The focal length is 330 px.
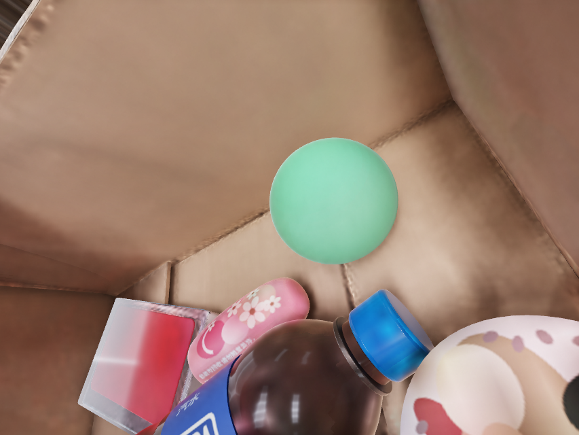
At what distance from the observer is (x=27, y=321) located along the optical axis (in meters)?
0.258

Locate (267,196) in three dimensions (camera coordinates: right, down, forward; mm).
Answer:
(-16, -15, 231)

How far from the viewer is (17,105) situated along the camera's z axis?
0.475 ft

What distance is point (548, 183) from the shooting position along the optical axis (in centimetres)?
10.5

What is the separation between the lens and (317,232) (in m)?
0.142

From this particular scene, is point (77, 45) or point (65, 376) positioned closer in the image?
point (77, 45)

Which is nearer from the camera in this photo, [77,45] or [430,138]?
[77,45]

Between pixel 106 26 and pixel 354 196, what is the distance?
116 mm

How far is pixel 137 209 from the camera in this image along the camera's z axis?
0.720 ft

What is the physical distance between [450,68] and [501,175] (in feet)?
0.175

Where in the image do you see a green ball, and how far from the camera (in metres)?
[327, 202], 0.137 metres

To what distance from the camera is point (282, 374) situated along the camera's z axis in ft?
0.380

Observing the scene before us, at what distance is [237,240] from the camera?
252mm

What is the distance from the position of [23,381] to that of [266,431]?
9.25 inches

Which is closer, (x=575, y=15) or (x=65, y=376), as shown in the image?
(x=575, y=15)

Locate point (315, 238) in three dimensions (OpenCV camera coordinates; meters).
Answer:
(0.011, 0.009, 0.144)

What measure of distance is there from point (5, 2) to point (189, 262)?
40.99 inches

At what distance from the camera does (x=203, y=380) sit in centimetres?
17.8
